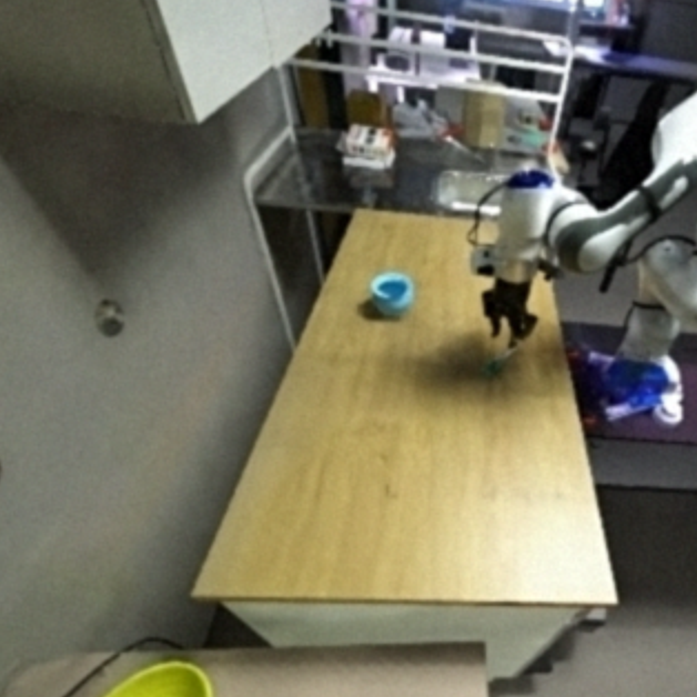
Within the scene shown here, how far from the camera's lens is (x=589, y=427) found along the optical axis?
92.6 cm

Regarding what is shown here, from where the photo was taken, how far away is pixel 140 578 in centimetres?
119.3

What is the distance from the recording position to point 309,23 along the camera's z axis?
1.24 meters

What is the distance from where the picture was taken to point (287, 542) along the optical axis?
72.6cm

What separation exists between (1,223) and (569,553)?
3.431ft

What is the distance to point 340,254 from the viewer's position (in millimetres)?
1346

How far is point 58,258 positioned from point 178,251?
360 mm

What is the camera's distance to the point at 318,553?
0.70 meters

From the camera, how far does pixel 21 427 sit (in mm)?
912

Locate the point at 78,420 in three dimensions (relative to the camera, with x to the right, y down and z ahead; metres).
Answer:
(-0.447, 0.153, 1.022)

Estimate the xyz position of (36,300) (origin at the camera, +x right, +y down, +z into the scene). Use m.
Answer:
(-0.458, -0.067, 0.939)

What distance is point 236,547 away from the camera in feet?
2.43

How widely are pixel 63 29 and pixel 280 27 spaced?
0.49 meters

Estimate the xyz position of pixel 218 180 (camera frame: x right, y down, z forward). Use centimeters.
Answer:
(-29.8, -48.8, 150.4)

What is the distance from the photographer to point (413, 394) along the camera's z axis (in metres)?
0.91
